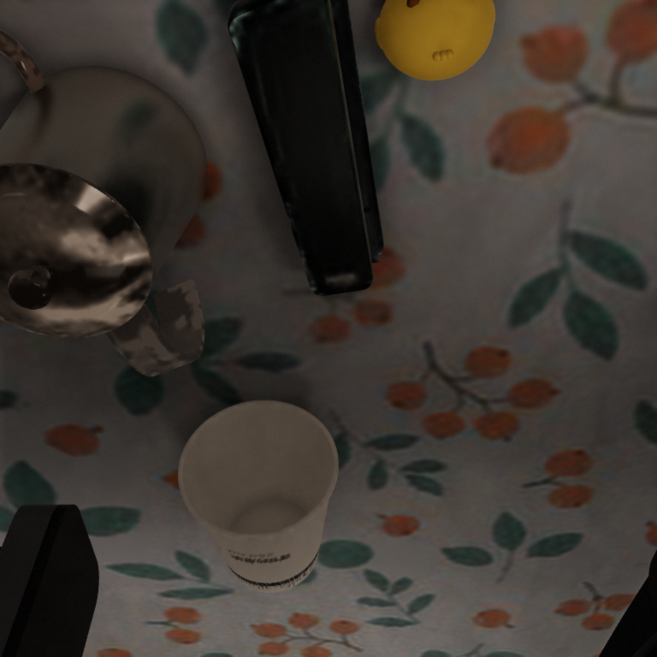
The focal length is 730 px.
How far to the side of the end effector does the white paper cup lie in meters? Use a full sentence. Answer: Lining my fingers up with the white paper cup takes a sideways move of 0.050 meters left.
How far into the scene is the white paper cup, counting from the camera in meters? Use a full sentence. Answer: The scene depth at the white paper cup is 0.413 meters.
fingertips to point column 14, row 115, forward component along the gripper's pointing direction only in meters? Use a full sentence. Answer: For the fingertips to be even with point column 14, row 115, the arm must advance 0.163 meters.
